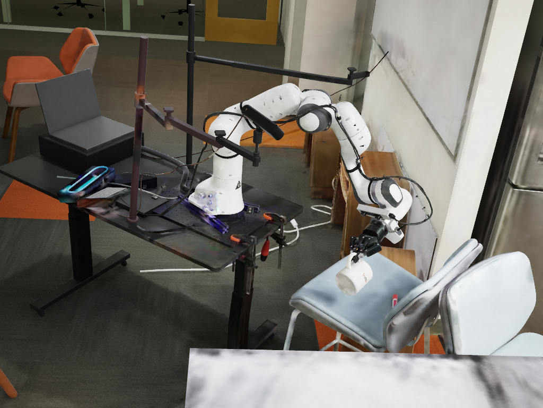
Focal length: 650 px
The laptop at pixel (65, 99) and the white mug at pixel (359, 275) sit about 1.58 m from each other.
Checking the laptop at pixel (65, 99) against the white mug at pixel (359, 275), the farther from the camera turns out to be the laptop.
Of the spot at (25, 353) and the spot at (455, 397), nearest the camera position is the spot at (455, 397).
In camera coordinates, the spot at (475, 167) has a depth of 2.78 m.
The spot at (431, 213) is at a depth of 2.29 m.
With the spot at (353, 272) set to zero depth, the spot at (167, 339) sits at 0.77 m.
